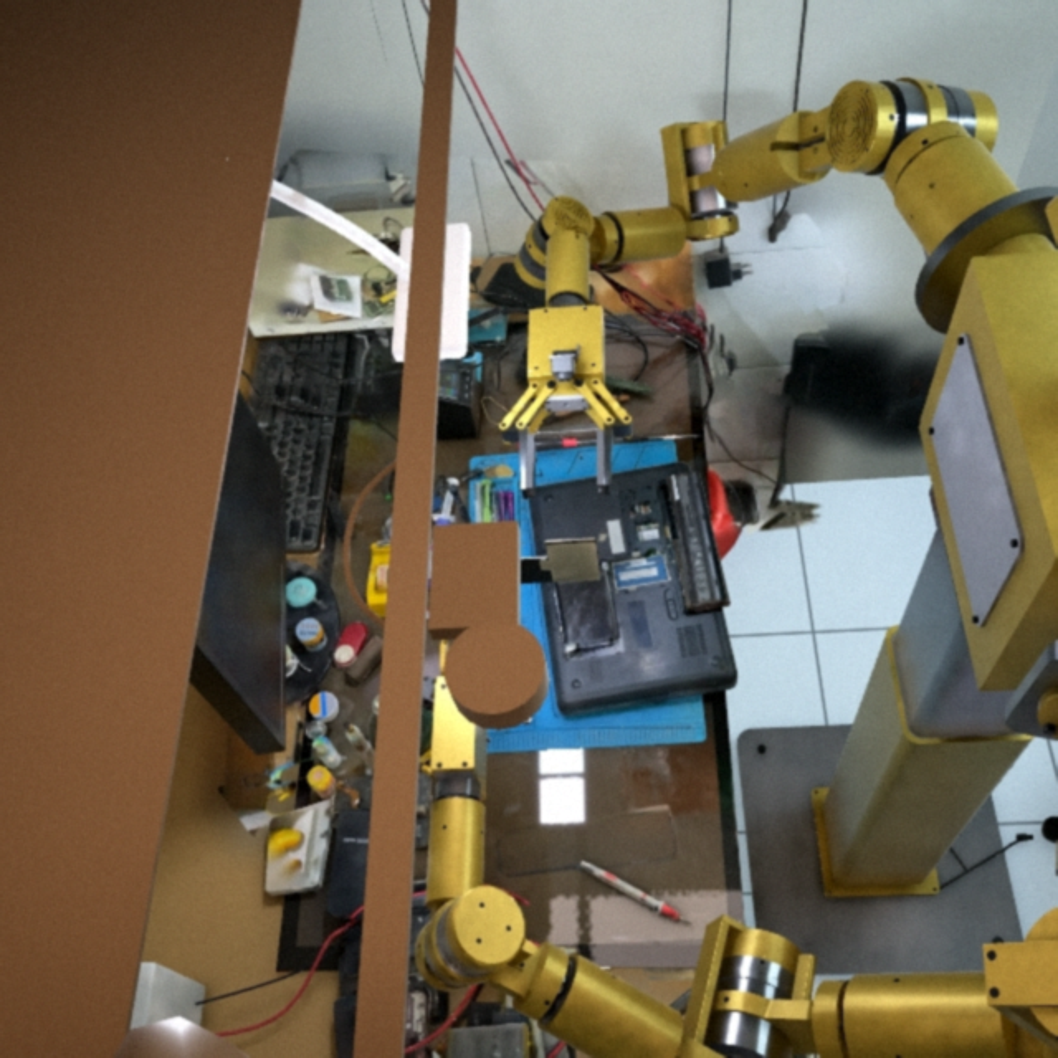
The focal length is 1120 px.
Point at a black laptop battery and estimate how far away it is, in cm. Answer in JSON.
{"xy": [696, 528], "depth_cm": 147.7}
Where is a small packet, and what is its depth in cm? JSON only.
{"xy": [347, 298], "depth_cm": 152.7}
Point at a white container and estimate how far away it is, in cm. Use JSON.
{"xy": [286, 840], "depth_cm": 136.2}
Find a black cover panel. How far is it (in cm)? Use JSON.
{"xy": [541, 571], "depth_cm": 116.8}
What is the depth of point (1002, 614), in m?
0.95
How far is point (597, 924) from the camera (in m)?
1.29
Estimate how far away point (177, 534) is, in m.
0.65
